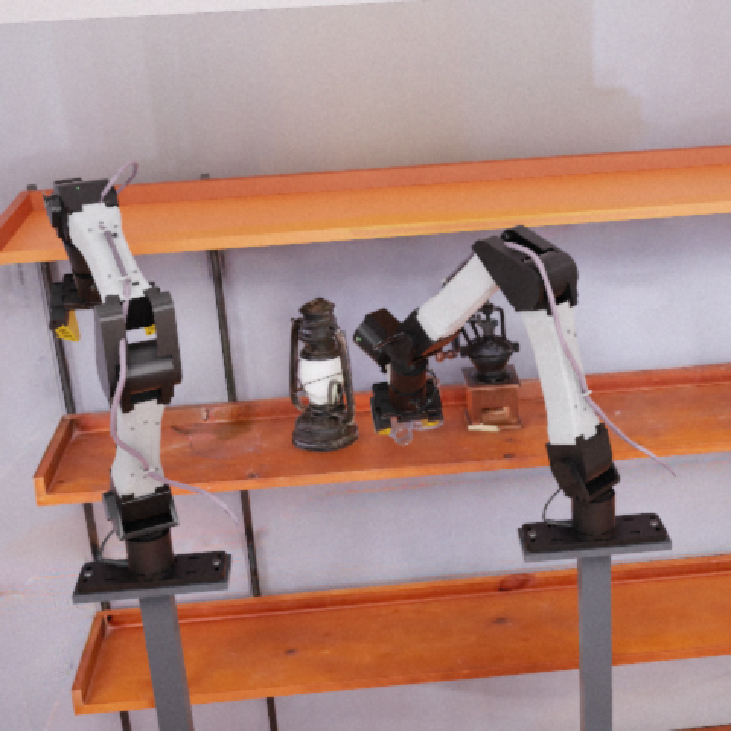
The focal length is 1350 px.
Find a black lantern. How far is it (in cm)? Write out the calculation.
Position in the image: (326, 378)
Opposite edges: (317, 298), (326, 451)
Size in the image = sqrt((326 - 317)**2 + (451 - 298)**2) = 153 px
True size ~ 25.7 cm
Distance = focal length * true size / size in the image = 1350 * 25.7 / 153 = 226.8 cm
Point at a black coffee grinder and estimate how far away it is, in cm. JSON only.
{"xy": [482, 408], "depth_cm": 236.4}
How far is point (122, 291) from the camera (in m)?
1.627
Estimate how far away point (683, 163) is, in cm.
230.1
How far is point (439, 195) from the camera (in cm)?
219.6
